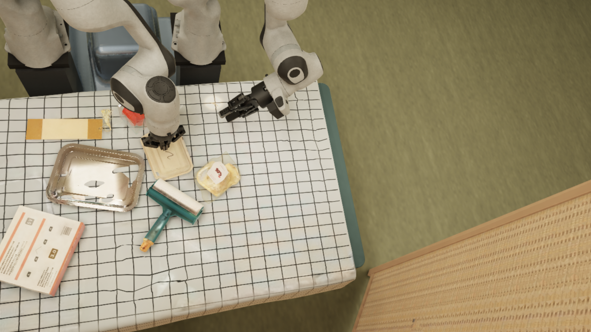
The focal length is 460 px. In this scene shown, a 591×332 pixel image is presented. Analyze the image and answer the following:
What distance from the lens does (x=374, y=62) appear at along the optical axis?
2.714 meters

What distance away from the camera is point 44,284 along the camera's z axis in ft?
3.925

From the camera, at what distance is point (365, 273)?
7.323ft

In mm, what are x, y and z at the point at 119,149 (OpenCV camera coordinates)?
(-543, -50, 1417)

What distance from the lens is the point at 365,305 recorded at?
2.067 m

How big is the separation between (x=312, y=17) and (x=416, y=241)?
1417mm

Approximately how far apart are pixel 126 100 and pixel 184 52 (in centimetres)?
48.7

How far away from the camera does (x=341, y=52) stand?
2.682 meters

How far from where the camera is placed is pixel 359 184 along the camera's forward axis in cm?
240.1

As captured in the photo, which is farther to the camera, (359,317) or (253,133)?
(359,317)

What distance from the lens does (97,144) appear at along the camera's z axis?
55.35 inches

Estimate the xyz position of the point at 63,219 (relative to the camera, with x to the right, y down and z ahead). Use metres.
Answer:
(-0.637, 0.148, 1.263)

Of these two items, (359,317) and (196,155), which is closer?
(196,155)

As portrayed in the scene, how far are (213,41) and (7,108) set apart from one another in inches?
25.71

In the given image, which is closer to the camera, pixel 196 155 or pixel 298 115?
pixel 196 155

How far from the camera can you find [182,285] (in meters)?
1.320

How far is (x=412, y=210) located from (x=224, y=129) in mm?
1287
